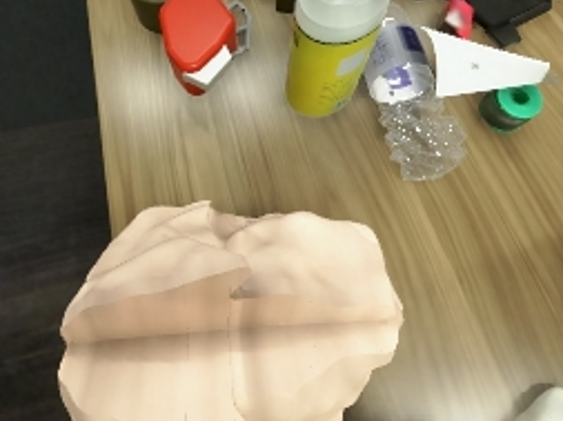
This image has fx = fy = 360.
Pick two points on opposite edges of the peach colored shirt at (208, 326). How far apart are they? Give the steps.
Physical size ≈ 17.9 cm
Edges: (93, 267), (353, 401)
Apparent size = √((353 − 93)² + (401 − 267)²) = 292 px
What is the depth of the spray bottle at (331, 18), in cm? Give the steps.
Physical size ≈ 6.9 cm
Edges: (293, 6), (377, 34)
Apparent size = √((377 − 293)² + (34 − 6)²) = 89 px
Depth = focal length × physical size / apparent size = 360 × 6.9 / 89 = 27.9 cm
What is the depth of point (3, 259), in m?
0.97
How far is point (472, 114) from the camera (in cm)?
38.8
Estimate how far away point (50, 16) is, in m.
1.33
